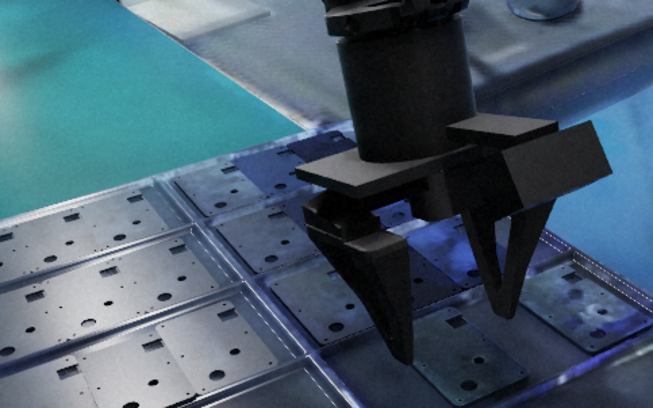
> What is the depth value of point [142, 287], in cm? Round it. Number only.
53
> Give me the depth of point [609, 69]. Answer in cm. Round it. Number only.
89
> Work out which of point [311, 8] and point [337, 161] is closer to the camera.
point [337, 161]
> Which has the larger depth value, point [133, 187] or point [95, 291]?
point [133, 187]
